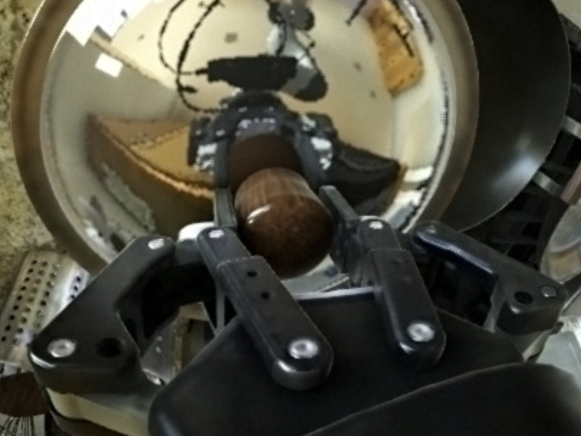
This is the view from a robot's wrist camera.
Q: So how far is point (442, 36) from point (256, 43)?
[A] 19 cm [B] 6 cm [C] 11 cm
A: [C] 11 cm
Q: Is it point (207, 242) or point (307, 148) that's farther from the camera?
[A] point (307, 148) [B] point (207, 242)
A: [A] point (307, 148)
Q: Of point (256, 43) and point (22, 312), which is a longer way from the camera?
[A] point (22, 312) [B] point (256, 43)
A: [A] point (22, 312)
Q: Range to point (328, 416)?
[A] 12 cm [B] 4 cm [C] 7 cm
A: [C] 7 cm
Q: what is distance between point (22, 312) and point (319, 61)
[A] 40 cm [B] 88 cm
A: [A] 40 cm
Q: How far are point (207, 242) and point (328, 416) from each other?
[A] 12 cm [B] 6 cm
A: [B] 6 cm
